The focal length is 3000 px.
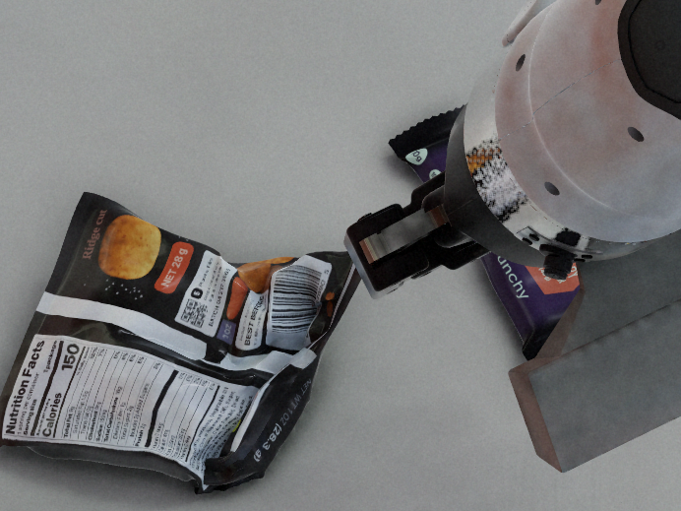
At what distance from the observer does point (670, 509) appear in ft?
4.144

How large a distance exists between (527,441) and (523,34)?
1.040ft

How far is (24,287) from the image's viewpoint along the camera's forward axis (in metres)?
1.345

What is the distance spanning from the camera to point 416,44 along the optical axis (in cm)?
141.5

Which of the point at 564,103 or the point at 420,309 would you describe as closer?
the point at 564,103

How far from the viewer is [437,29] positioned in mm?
1419

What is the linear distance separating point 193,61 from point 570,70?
0.508m

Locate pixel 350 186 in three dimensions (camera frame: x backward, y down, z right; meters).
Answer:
(-1.369, -0.031, 0.005)

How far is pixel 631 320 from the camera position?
3.453ft

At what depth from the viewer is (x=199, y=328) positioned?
1291 millimetres

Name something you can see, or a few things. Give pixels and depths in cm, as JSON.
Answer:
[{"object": "snack packet", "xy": [219, 332], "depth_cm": 129.1}]

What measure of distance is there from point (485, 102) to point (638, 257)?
0.084 metres

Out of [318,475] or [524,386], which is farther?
[318,475]

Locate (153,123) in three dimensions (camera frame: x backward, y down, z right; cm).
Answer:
(-139.5, -6.1, -8.7)

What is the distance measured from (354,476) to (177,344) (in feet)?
0.311

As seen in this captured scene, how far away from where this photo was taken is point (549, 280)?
4.320 feet

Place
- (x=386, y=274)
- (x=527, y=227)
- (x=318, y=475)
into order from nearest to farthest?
(x=527, y=227)
(x=386, y=274)
(x=318, y=475)

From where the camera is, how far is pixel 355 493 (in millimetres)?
1275
